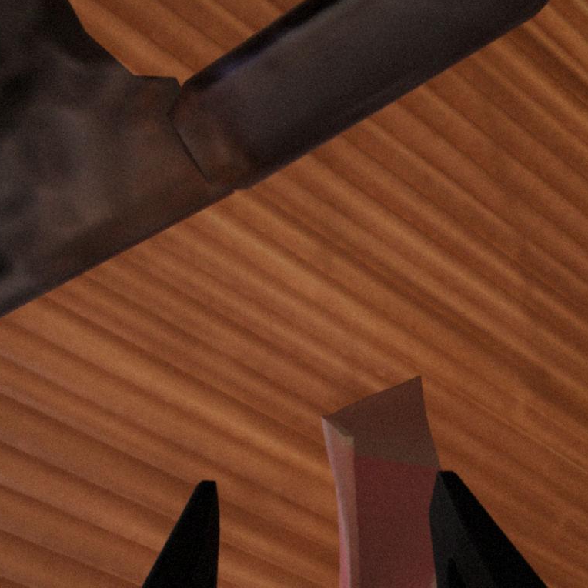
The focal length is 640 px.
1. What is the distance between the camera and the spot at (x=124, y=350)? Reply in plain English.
From the lens, the spot at (x=124, y=350) is about 149 mm away.
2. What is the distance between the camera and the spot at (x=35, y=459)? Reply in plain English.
From the lens, the spot at (x=35, y=459) is about 145 mm away.
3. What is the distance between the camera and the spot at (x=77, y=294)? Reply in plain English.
From the lens, the spot at (x=77, y=294) is about 145 mm away.
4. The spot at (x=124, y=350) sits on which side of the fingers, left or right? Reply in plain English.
To grasp the spot at (x=124, y=350), the jaws have to slide left.
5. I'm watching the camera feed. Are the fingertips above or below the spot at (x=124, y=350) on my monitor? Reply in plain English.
In the image, the fingertips are below the spot at (x=124, y=350).
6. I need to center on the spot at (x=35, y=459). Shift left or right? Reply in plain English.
Measured against the claw, the spot at (x=35, y=459) lies left.
